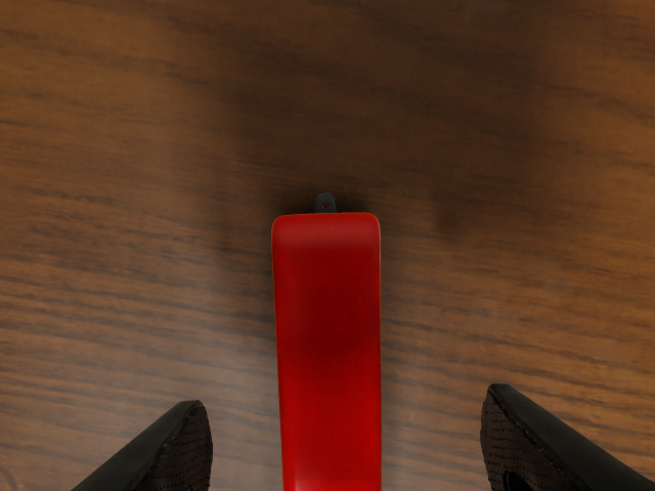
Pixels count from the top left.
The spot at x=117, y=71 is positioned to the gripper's left.
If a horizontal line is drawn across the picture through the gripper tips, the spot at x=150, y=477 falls below it.
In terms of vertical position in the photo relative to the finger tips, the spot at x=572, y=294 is further up.
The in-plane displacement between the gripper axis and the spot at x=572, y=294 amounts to 64 mm to the right and 3 mm up.
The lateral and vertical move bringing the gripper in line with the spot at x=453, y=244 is 31 mm to the right and 16 mm up.
